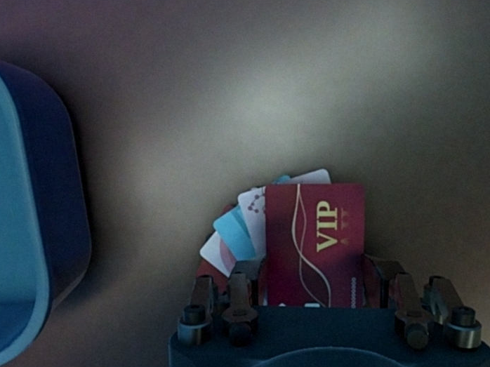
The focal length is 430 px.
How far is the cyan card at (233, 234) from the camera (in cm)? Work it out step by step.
Actual span ≈ 1.6 cm
Edge pixels: (222, 239), (248, 230)
Apparent span = √((248 - 222)² + (239 - 230)²) = 28 px
Depth = focal length × actual span / apparent span = 430 × 1.6 / 28 = 24.6 cm
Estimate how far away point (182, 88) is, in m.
0.251
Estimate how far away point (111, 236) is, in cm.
26.9
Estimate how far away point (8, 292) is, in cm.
26.8
